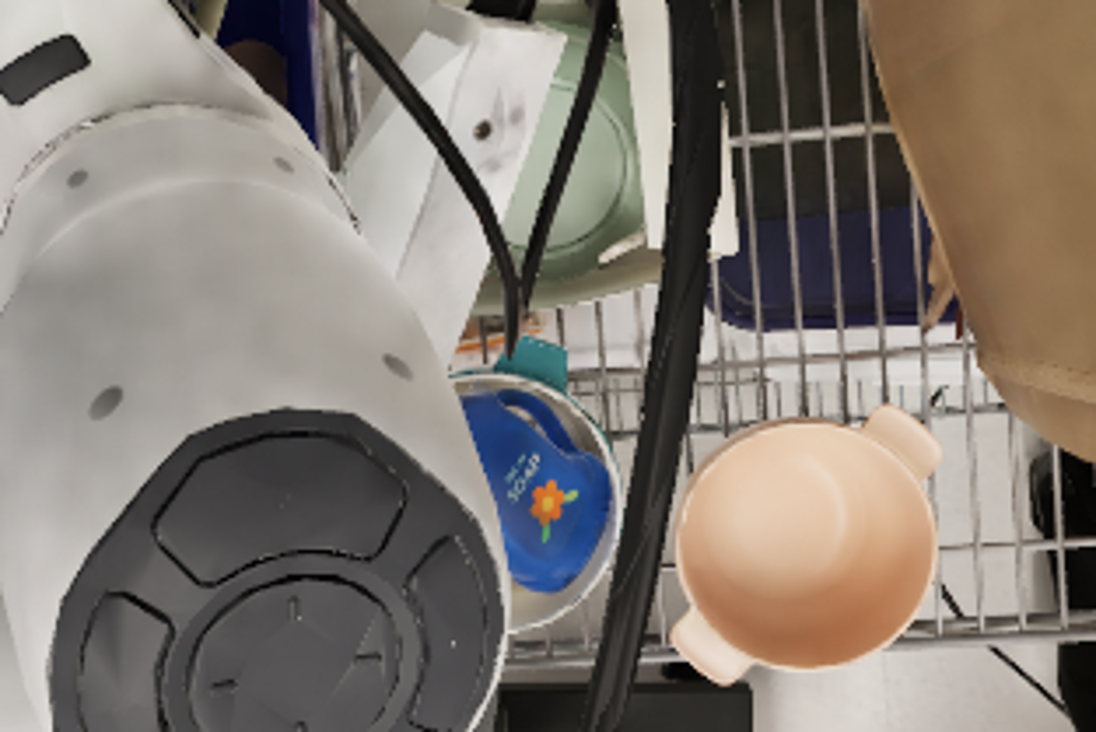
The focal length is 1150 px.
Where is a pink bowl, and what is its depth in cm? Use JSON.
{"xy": [754, 555], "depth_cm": 59.1}
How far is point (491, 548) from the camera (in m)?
0.178
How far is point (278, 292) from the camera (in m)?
0.185
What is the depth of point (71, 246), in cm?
21.0
